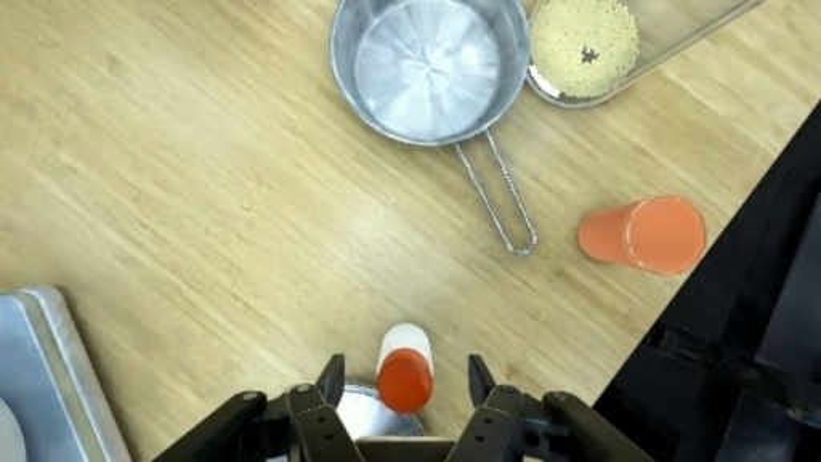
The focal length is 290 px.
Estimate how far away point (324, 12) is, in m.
0.204
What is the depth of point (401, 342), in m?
0.163
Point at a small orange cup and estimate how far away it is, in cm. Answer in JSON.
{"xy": [679, 238], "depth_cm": 16.2}
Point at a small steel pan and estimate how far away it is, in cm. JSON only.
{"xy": [486, 53], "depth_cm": 20.2}
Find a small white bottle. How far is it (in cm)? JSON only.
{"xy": [398, 340], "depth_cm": 16.6}
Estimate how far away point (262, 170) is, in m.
0.201
